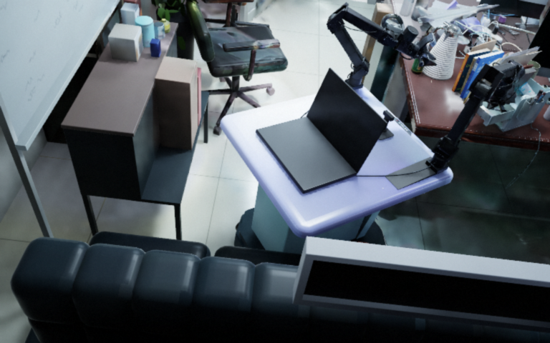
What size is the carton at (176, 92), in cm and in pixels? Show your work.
True span: about 45.7 cm
Edge pixels: (176, 58), (176, 147)
Span in pixels = 147 - 58 = 89 px
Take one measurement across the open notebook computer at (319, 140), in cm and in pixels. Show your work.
True span: about 41.0 cm
Edge pixels: (285, 170), (366, 102)
Span in pixels = sqrt((366 - 285)^2 + (170 - 102)^2) = 106 px
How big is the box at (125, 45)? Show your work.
True span: about 16.5 cm
Edge pixels: (123, 60), (128, 25)
Span in pixels = sqrt((128 - 123)^2 + (60 - 25)^2) = 35 px
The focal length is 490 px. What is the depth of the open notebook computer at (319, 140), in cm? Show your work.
Distance = focal length * true span / span in pixels = 490 * 41.0 / 106 = 189.5 cm
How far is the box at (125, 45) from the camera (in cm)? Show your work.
Distance = focal length * true span / span in pixels = 490 * 16.5 / 35 = 231.0 cm
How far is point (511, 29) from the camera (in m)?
2.983
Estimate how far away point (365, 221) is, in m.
2.388
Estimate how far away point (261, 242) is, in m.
2.400
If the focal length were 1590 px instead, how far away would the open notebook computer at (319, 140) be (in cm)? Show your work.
Distance = focal length * true span / span in pixels = 1590 * 41.0 / 106 = 615.0 cm
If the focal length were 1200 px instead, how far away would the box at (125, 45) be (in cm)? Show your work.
Distance = focal length * true span / span in pixels = 1200 * 16.5 / 35 = 565.7 cm
